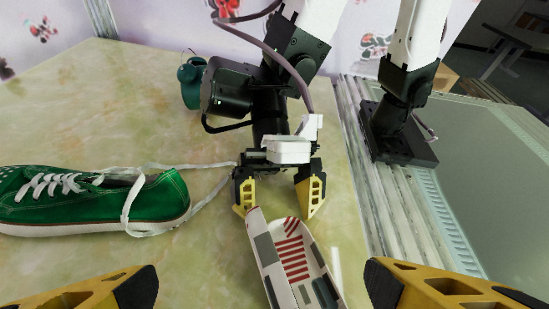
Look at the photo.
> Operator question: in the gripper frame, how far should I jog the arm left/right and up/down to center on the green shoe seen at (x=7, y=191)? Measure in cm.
Left: 29.7 centimetres, down: 4.6 centimetres
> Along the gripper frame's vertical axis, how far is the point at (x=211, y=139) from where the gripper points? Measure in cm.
Down: 2.8 centimetres
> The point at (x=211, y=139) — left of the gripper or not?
Yes
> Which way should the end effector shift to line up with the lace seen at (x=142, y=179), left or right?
Left
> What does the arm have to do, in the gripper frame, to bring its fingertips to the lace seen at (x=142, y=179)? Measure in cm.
Left: 13.3 centimetres, down: 2.8 centimetres, forward: 16.9 centimetres
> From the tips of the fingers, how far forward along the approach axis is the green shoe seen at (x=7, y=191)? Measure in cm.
About 18.0 centimetres
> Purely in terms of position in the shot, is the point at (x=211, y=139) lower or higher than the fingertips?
Higher
